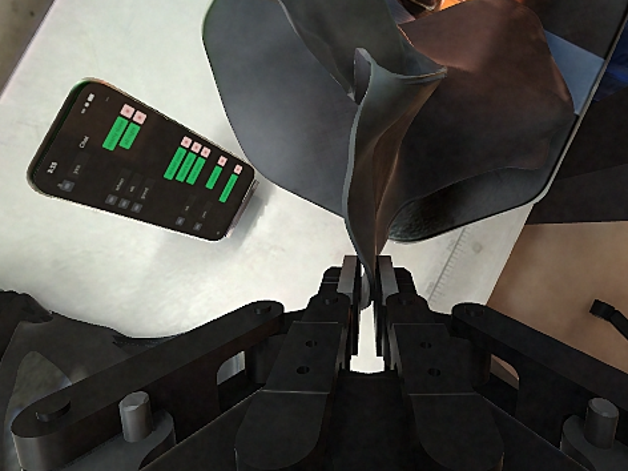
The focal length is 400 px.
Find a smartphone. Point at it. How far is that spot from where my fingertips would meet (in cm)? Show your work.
Where the fingertips would meet: pixel (367, 285), depth ≈ 15.3 cm
Smartphone: pixel (143, 185), depth ≈ 29.2 cm
Forward = object depth - fingertip depth = 29.2 - 15.3 = 13.9 cm
Right of the fingertips ≈ -16.4 cm
Down from the fingertips ≈ -4.8 cm
Straight-line distance = √(forward² + right² + down²) = √(13.9² + (-16.4)² + (-4.8)²) = 22.0 cm
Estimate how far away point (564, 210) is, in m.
0.75
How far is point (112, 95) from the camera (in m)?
0.26
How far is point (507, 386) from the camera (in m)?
0.11
